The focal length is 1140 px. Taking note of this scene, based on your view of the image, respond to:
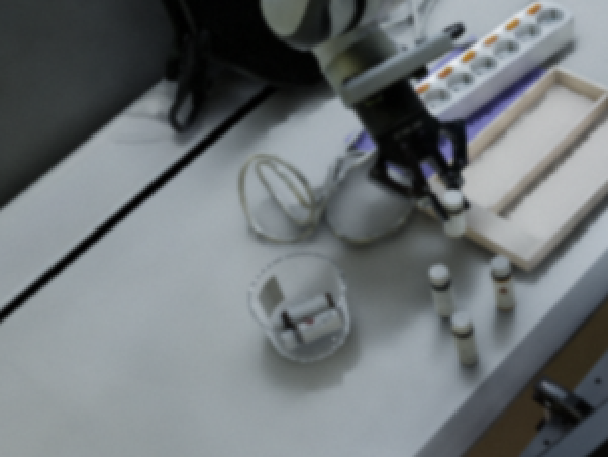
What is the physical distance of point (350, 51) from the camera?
1.313 m

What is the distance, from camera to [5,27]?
4.986 feet

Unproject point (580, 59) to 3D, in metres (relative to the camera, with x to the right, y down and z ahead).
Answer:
(0.385, -0.235, 1.574)

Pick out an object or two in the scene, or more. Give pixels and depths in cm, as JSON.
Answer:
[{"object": "wooden tray", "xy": [528, 180], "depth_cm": 143.3}, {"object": "clear plastic container", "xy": [281, 288], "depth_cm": 138.3}, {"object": "white power strip", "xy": [471, 87], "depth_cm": 152.3}, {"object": "coiled light grey cable", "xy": [330, 183], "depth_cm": 148.1}]

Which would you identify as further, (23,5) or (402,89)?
(23,5)

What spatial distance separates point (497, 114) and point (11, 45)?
668mm

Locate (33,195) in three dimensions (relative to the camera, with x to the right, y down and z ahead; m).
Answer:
(-0.392, -0.048, 1.642)

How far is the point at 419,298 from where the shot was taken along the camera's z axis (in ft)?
4.491

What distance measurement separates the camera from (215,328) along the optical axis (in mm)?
1408

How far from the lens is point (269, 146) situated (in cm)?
159.9

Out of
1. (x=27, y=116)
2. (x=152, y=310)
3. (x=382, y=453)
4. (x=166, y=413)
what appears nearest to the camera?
(x=382, y=453)

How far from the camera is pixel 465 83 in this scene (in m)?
1.558

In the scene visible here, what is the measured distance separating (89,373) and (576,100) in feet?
2.391

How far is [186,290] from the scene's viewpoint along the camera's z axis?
1.459 meters

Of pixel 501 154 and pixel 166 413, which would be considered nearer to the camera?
pixel 166 413

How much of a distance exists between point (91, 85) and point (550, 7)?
67.2 cm

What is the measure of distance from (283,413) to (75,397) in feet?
0.877

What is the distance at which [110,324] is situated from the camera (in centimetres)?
145.0
